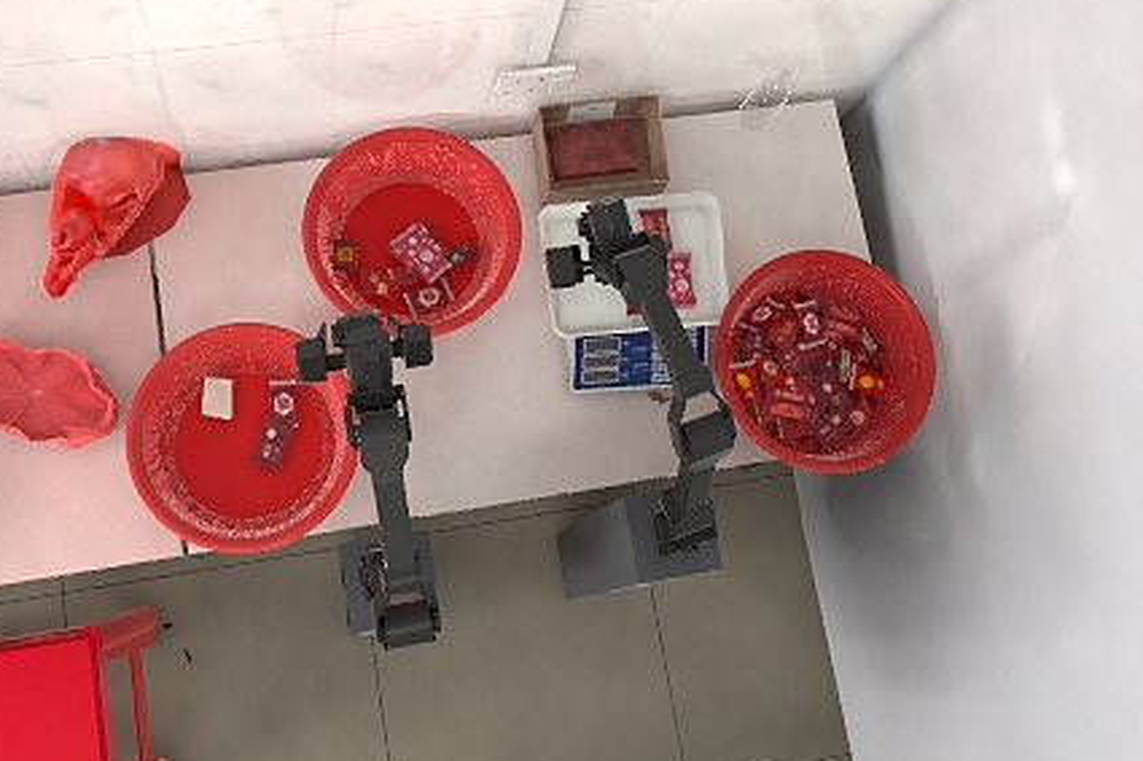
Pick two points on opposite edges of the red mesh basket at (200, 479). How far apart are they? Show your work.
Actual size ≈ 34.6 cm
Edges: (243, 323), (243, 553)
Apparent size = 553 − 323 = 230 px
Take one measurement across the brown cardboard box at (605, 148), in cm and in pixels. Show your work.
Actual size ≈ 22.2 cm
Edges: (535, 157), (666, 142)
Apparent size = √((666 − 535)² + (157 − 142)²) = 132 px
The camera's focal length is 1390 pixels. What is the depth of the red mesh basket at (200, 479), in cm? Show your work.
Depth = focal length × actual size / apparent size = 1390 × 34.6 / 230 = 209.1 cm
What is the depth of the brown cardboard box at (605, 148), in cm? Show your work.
Depth = focal length × actual size / apparent size = 1390 × 22.2 / 132 = 233.8 cm
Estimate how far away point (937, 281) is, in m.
2.301
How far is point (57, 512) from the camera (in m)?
2.131
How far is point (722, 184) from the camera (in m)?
2.417
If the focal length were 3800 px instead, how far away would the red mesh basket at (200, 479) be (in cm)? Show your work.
Depth = focal length × actual size / apparent size = 3800 × 34.6 / 230 = 571.7 cm
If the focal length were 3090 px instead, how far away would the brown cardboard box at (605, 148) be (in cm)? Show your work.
Depth = focal length × actual size / apparent size = 3090 × 22.2 / 132 = 519.7 cm
